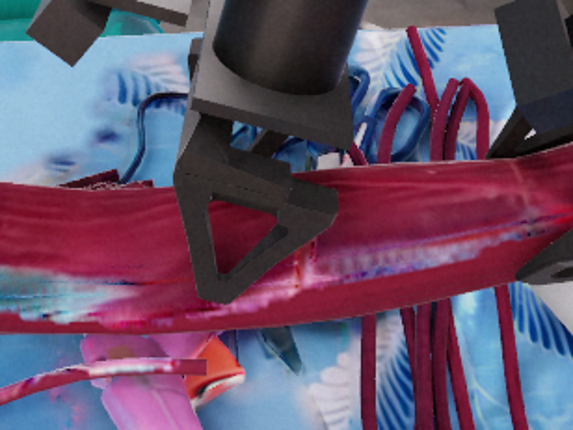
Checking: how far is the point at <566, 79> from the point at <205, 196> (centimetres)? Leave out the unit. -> 15
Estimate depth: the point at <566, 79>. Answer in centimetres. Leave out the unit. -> 38
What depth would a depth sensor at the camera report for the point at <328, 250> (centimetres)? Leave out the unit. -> 49
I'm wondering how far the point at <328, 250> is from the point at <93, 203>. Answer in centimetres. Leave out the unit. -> 12
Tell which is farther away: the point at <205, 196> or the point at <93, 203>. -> point at <93, 203>
